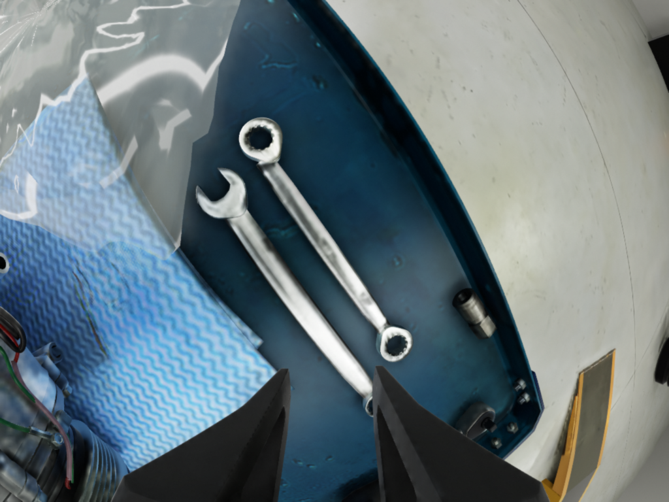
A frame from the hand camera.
the depth at the small metal coupler located at [485, 330]? (in millimetres) Answer in a sentence. The small metal coupler located at [485, 330] sits 178 millimeters from the camera.
Between the dark handled ratchet located at [479, 423] and the silver ring wrench located at [274, 150], which is nearer the lens? Answer in a sentence. Weighing the silver ring wrench located at [274, 150] against the dark handled ratchet located at [479, 423] for camera distance, the nearer is the silver ring wrench.
Assess if the surface at [440, 123] is at a larger distance from the camera than the silver combination wrench located at [258, 253]. (Y/N) Y
Give the depth of the surface at [588, 319] relative to the camera. (in millimetres) Answer in a sentence. Seen from the camera, the surface at [588, 319] lies at a depth of 1329 millimeters.
Which one is deeper in the image, the surface at [437, 250] or the surface at [468, 63]? Answer in a sentence. As for the surface at [468, 63] and the surface at [437, 250], the farther away is the surface at [468, 63].
Now find how far the surface at [238, 223] is from the small metal coupler located at [485, 330]. (in millimetres) Answer in a sentence. Between the small metal coupler located at [485, 330] and the surface at [238, 223], the distance is 167 millimeters.
Between the surface at [564, 182] and the surface at [238, 223], which is nearer the lens? Answer in a sentence. In this photo, of the surface at [238, 223] and the surface at [564, 182], the one closer to the camera is the surface at [238, 223].
Estimate the camera's range to the surface at [347, 106]. (in millimetres) Answer in a sentence. The surface at [347, 106] sits 165 millimeters from the camera.
